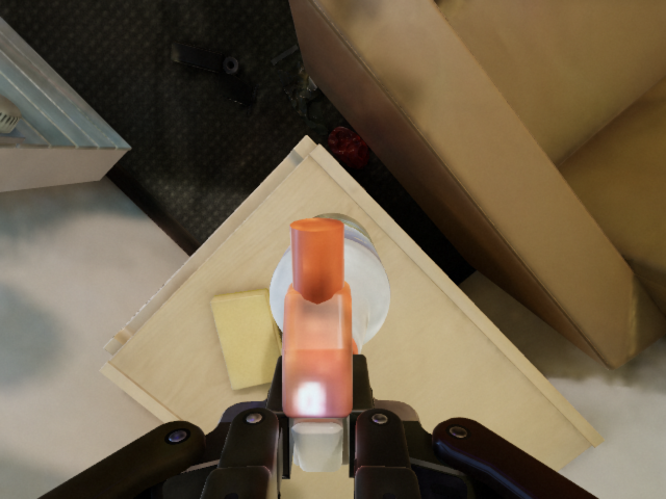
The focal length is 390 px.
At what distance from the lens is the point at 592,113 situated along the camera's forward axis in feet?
2.340

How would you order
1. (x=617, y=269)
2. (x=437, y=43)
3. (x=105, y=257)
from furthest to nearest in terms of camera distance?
(x=105, y=257) → (x=617, y=269) → (x=437, y=43)

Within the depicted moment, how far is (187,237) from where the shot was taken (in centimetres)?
118.3

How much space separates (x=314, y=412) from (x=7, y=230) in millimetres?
778

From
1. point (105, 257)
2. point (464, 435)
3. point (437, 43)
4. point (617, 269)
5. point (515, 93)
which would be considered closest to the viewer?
point (464, 435)

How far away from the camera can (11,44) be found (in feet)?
2.822

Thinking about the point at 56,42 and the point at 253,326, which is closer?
the point at 253,326

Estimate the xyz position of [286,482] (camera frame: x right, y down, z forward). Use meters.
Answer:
(-0.064, 0.322, 0.540)

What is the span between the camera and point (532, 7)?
651 millimetres

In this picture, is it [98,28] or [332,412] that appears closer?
[332,412]

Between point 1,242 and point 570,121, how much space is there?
3.257ft

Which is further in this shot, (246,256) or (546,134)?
(546,134)

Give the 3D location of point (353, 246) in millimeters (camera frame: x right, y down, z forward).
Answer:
(14, -2, 262)

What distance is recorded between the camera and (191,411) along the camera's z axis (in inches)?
20.21

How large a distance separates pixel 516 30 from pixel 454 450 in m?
0.761

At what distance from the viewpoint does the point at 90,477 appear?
80 millimetres

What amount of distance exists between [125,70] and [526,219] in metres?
1.119

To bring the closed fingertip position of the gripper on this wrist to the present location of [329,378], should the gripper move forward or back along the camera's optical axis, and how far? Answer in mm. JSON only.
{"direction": "back", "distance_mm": 43}

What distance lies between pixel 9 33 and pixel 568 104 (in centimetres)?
118.3

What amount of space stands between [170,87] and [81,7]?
0.977 ft

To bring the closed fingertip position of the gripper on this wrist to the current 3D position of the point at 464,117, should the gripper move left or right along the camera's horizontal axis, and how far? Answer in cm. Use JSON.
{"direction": "right", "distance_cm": 16.1}

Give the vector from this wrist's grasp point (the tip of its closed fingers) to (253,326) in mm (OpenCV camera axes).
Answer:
(-90, 44, 318)

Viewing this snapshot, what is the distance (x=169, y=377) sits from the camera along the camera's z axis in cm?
50.2

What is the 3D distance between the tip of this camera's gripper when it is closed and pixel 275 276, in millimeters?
130

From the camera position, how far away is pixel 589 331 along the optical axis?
539mm

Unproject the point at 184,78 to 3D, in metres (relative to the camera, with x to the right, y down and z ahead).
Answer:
(-0.417, -0.481, 1.104)

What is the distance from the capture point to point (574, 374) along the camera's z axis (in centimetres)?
64.6
